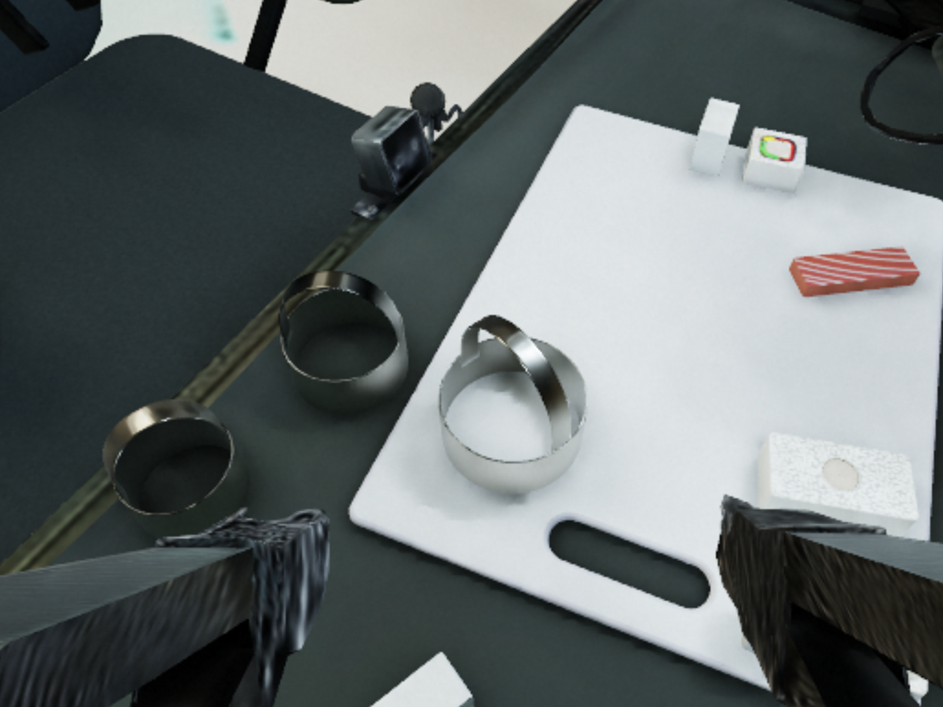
fingertip-to-large biscuit cutter at (471, 363) distance: 289 millimeters
fingertip-to-biscuit cutter at (368, 394) distance: 299 millimeters
fingertip-to-small biscuit cutter at (140, 442) distance: 318 millimeters
fingertip-to-salmon slice at (863, 275) distance: 408 millimeters
fingertip-to-pixel (337, 478) distance: 294 millimeters
fingertip-to-pixel (449, 682) distance: 214 millimeters
